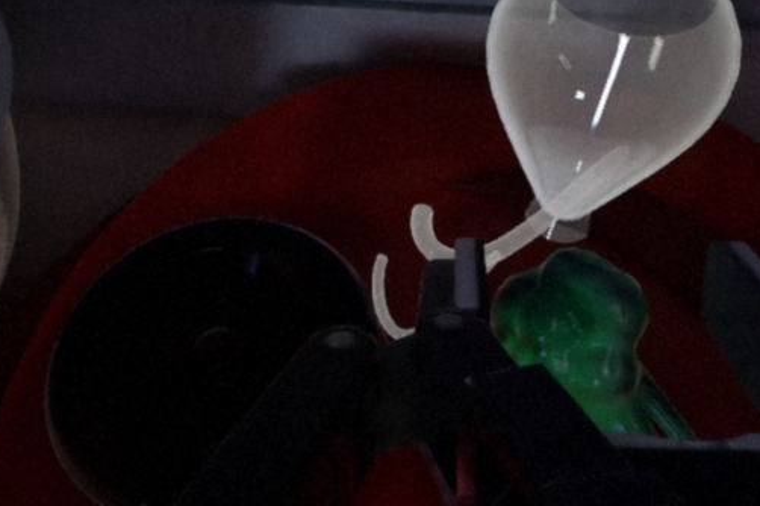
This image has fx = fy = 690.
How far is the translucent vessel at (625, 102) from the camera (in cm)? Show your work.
True span: about 5.4 cm
Edge pixels: (495, 101), (726, 103)
Span in the image = sqrt((726 - 495)^2 + (103 - 101)^2) = 231 px
Depth = focal length * true span / span in the image = 690 * 5.4 / 231 = 16.1 cm
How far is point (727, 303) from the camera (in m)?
0.148
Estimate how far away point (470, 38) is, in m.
0.228
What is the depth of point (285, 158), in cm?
21.7
